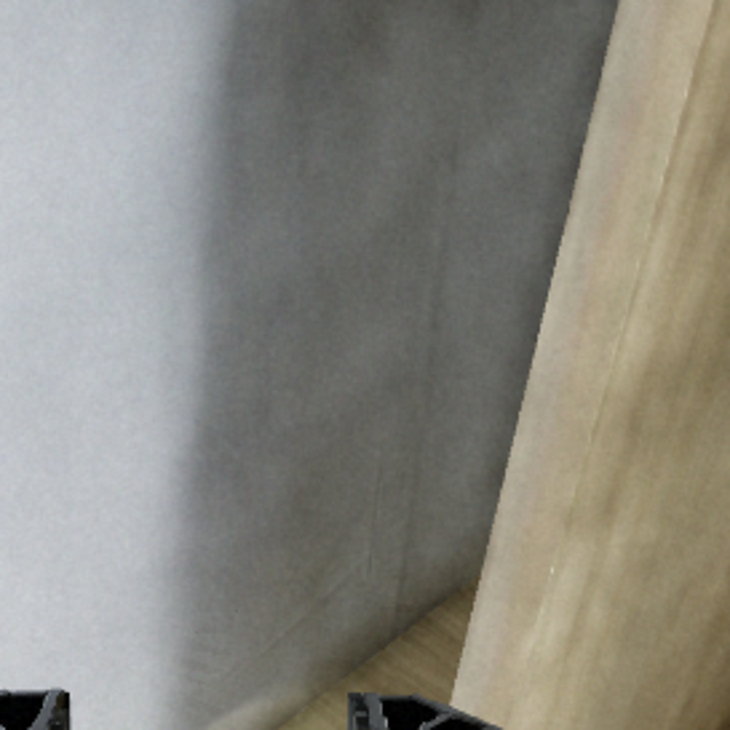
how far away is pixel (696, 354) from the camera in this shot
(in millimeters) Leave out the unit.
275

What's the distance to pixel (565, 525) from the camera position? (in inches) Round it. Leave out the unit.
10

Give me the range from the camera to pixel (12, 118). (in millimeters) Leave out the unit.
259

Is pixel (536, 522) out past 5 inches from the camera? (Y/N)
Y

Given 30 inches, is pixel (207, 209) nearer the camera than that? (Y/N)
Y

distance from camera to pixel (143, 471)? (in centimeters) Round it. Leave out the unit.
34

